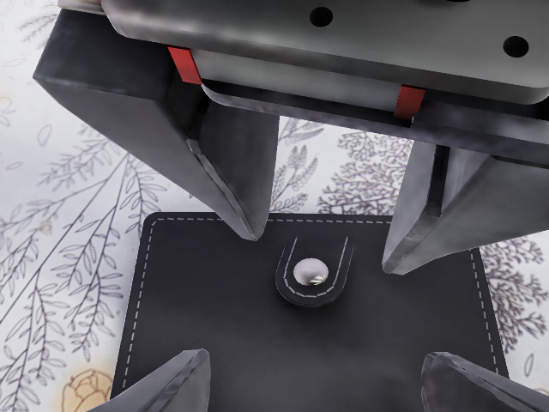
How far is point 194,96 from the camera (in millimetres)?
87

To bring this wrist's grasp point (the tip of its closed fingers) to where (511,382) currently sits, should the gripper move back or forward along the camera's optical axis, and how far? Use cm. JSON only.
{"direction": "back", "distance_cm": 2.5}

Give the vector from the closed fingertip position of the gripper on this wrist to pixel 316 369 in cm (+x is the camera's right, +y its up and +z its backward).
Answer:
(0.2, -1.5, -2.8)

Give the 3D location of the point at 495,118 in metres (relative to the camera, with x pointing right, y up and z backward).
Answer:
(0.026, 0.010, -0.063)

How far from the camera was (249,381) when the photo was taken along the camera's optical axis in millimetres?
141

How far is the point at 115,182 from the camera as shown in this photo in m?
0.205

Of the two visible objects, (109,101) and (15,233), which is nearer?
(109,101)

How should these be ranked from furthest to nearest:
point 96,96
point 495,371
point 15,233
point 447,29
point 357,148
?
point 357,148 → point 15,233 → point 495,371 → point 96,96 → point 447,29

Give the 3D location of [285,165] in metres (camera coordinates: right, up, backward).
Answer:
(0.004, 0.016, -0.210)

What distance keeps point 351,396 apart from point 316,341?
0.056 feet

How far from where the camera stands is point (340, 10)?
5.6 cm

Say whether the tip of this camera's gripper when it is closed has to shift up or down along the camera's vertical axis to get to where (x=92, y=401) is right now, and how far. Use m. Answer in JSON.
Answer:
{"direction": "down", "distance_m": 0.029}

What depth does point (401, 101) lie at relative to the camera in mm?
63

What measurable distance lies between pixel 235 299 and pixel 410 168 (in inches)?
2.49

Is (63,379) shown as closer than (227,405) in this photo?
No

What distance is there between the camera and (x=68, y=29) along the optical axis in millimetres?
81

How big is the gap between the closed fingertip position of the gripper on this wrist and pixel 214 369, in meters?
0.040

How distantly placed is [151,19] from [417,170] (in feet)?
0.233

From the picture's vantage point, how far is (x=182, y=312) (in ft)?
0.500

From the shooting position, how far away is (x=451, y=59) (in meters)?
0.053

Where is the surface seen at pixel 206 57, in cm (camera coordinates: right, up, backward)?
(-0.8, 1.8, -6.5)

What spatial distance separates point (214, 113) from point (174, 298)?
7.8 cm

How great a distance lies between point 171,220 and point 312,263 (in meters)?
0.048

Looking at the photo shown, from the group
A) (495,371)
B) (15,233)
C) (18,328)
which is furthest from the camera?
(15,233)

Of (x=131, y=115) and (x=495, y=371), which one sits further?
(x=495, y=371)

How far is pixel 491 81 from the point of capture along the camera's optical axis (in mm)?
52
